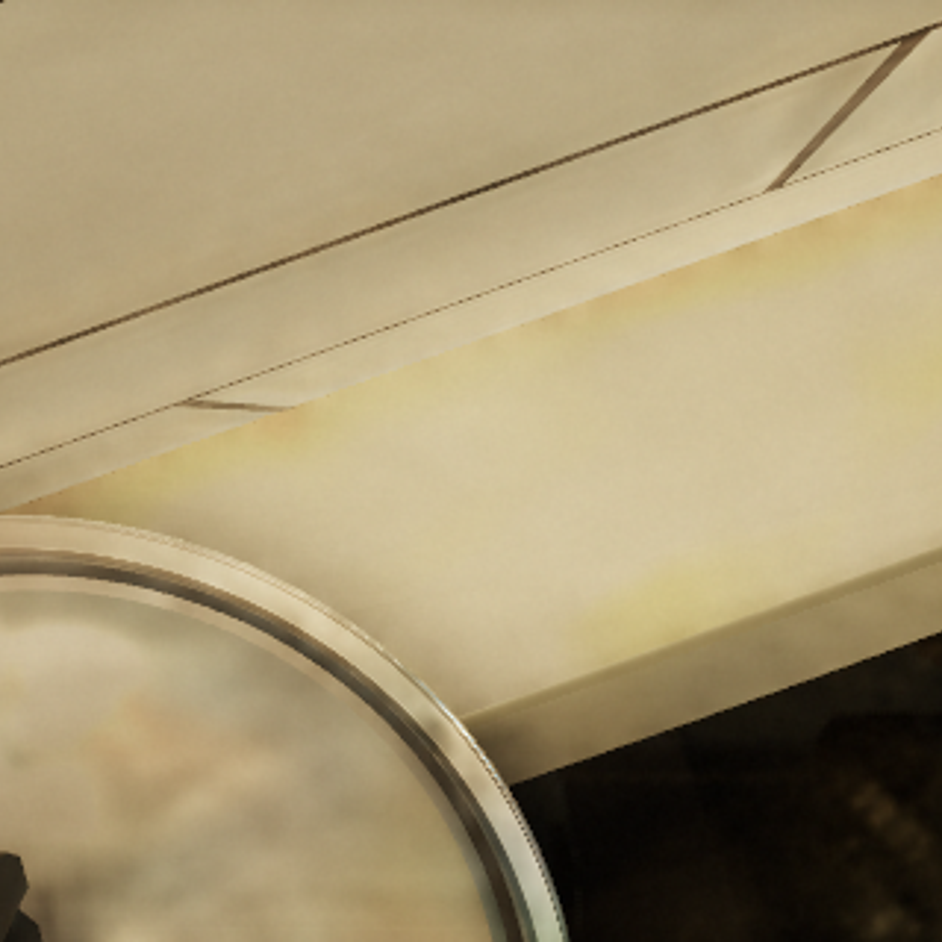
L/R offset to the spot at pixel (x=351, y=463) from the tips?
Left 1.6 centimetres.
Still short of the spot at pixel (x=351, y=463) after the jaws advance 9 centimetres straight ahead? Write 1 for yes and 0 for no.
0
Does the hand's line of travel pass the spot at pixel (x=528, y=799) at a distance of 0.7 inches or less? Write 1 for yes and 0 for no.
1
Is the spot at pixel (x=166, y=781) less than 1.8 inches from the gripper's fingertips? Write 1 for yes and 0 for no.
1
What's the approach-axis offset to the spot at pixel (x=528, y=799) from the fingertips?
2.0 centimetres.
